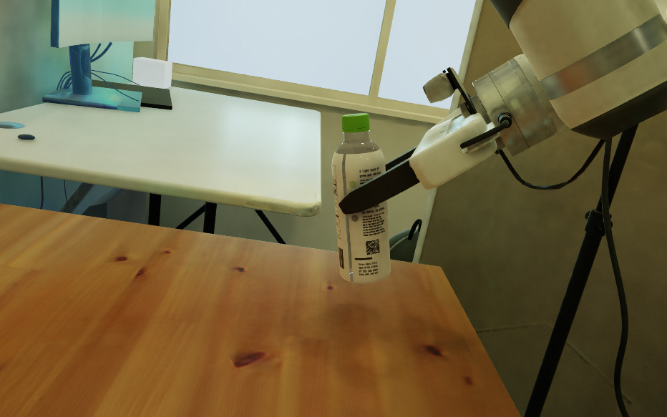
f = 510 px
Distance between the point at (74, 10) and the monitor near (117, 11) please Looks like 12.6 inches.
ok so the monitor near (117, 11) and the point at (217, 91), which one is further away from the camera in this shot The point at (217, 91), by depth.
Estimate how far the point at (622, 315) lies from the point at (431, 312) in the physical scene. It's about 9.2 inches.
